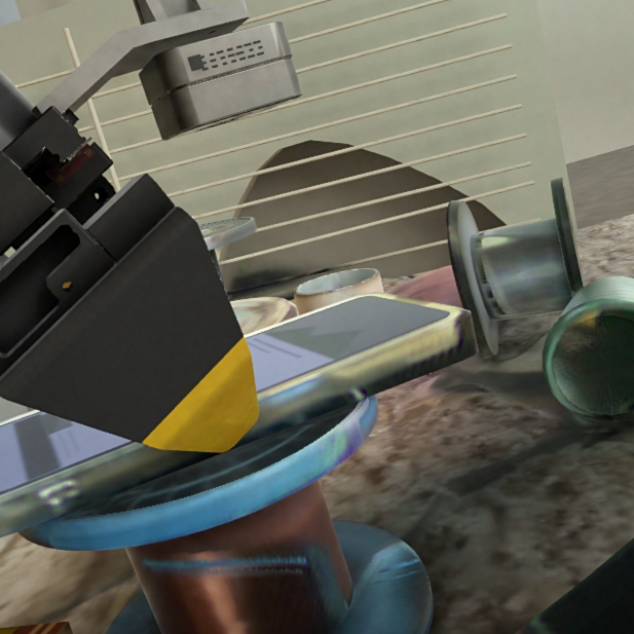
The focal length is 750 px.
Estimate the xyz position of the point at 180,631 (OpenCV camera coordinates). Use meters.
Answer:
(-0.046, 0.106, 0.253)

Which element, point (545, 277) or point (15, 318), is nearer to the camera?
point (15, 318)

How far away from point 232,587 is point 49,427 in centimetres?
8.1

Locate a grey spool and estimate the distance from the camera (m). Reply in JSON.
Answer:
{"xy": [496, 272], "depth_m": 0.475}

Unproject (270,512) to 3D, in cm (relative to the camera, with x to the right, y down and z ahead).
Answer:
(-1.5, 6.3, 24.2)

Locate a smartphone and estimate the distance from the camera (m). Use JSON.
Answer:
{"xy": [374, 357], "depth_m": 0.240}

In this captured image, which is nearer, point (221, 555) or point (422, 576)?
point (221, 555)

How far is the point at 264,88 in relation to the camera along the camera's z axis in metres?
0.23

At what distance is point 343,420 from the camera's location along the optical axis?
228mm

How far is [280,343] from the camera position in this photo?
0.28 metres

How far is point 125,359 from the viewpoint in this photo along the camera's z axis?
6.96 inches

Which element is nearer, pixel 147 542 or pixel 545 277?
pixel 147 542

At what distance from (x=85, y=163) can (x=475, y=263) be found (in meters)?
0.30

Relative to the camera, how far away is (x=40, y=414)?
0.27 meters

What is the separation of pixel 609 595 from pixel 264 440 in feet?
0.41

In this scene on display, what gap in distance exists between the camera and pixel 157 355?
0.589ft

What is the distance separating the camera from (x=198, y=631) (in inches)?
9.78

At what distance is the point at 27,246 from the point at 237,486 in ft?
0.27

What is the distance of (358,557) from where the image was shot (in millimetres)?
303
